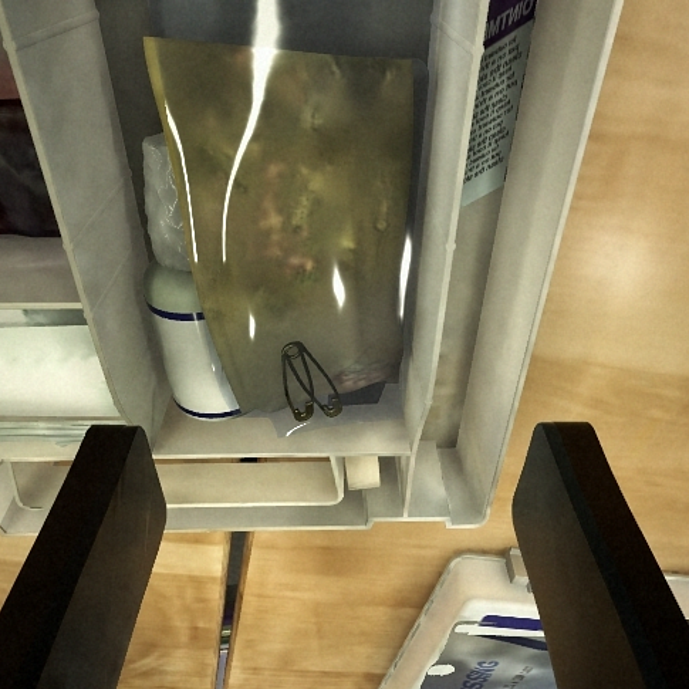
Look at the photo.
- Quick check: the grey packet at 529,681 or the plastic packet at 280,137, which is closer to the claw?
= plastic packet
- Let me know the depth of the surface at 486,603. [centimeters]
= 27.9
- If you want to line up with the surface at 486,603, is it a left or a right move?
= right
- Based on this wrist cam shot, is the surface at 415,590 left of where the TCP is now?
= Nope.
- Report fingertip-to-surface at 566,158 range. [centimeters]
= 9.9
- From the camera, how far is the surface at 415,590 (centimeters)?
= 31.9
